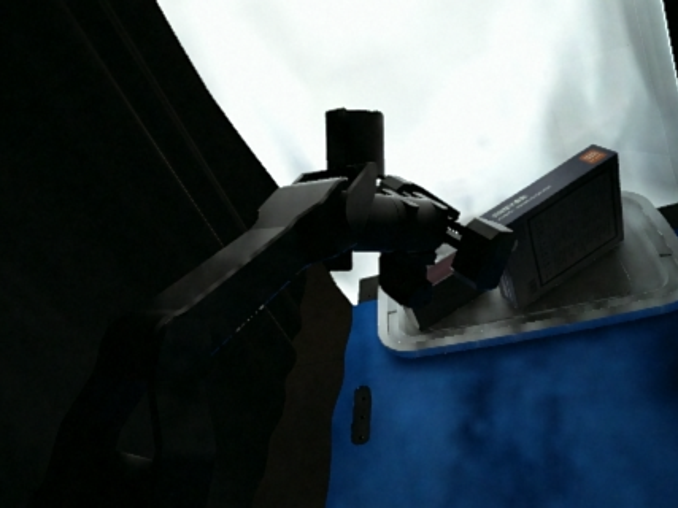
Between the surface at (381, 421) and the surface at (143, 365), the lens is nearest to the surface at (143, 365).
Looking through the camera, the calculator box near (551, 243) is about 24.2 inches away.
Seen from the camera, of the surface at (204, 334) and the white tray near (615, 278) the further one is the white tray near (615, 278).
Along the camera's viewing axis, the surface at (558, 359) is 22.7 inches out.
